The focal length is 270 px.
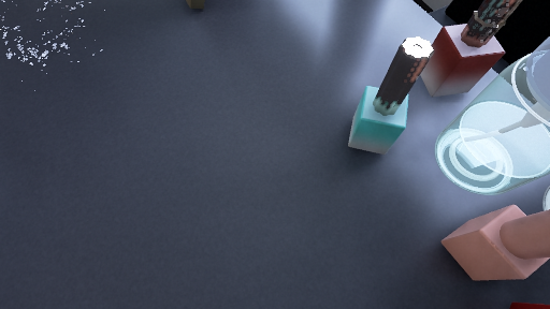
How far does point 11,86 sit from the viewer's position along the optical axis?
23.1 cm

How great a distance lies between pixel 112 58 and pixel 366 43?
0.225 m

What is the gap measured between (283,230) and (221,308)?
0.056 meters

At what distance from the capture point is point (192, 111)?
21.3cm

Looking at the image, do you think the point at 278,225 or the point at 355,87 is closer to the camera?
the point at 278,225

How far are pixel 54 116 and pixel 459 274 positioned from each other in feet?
0.997

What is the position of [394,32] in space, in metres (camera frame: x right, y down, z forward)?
(0.107, -0.109, 0.243)

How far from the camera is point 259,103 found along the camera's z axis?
214mm

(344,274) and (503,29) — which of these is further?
(503,29)

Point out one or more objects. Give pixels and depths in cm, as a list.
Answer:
- pink nail polish bottle (472,239): 13.8 cm
- red nail polish bottle (452,54): 18.0 cm
- teal nail polish bottle (370,129): 16.8 cm

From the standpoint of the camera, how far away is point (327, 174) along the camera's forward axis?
18.6 cm

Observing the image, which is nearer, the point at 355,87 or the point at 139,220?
the point at 139,220

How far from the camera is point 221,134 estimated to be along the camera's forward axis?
0.203 meters

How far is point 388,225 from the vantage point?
0.558ft

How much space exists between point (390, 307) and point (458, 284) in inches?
1.64

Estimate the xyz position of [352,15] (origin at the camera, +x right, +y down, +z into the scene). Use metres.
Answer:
(0.073, -0.130, 0.255)

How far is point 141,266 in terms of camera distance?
0.540 feet

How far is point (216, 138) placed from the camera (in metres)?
0.202
